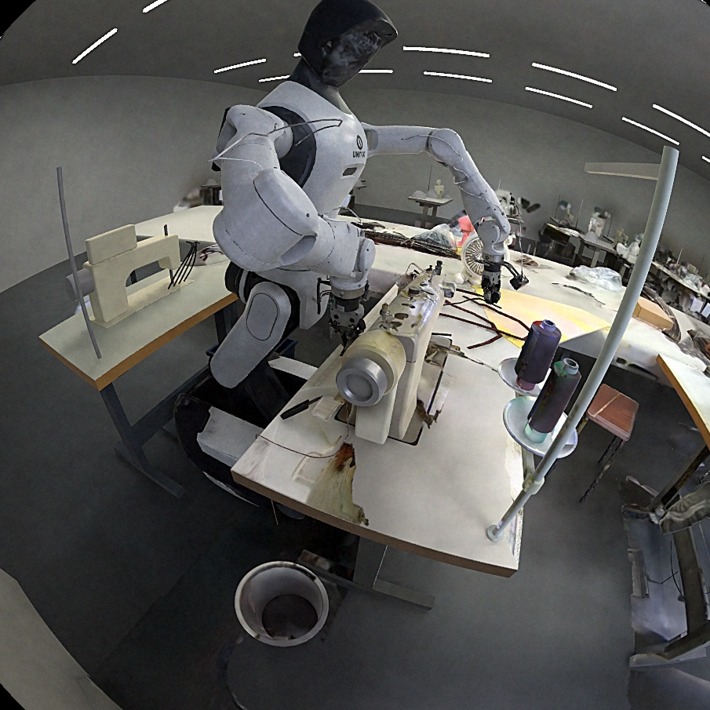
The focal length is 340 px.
What is the distance between the waste bucket near (283, 594) and the cream sewing machine near (388, 338), measured point to point?
95.4 cm

I'd like the distance from the camera to the point at (653, 209).
19.7 cm

Give me the depth of the sewing machine handwheel near (367, 375).
50.6 cm

How far off is the cream sewing machine near (388, 338) from whoever took this picture?
56.5 cm

I'm wondering how far the brown stool near (622, 413) is from the sewing machine handwheel near (367, 375).
133.8 cm

